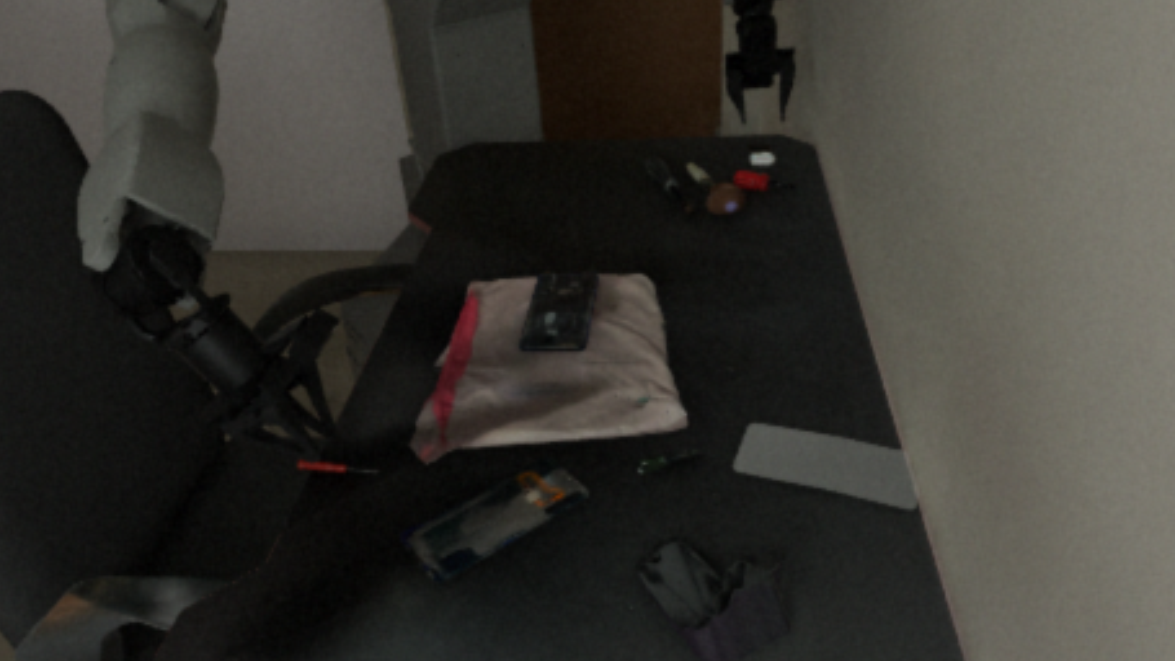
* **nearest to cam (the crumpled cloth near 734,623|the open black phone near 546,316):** crumpled cloth
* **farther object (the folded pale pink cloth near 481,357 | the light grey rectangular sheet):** folded pale pink cloth
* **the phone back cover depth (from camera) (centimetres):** 79
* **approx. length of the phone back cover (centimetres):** 16
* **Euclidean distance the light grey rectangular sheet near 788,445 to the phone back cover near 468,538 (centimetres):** 30
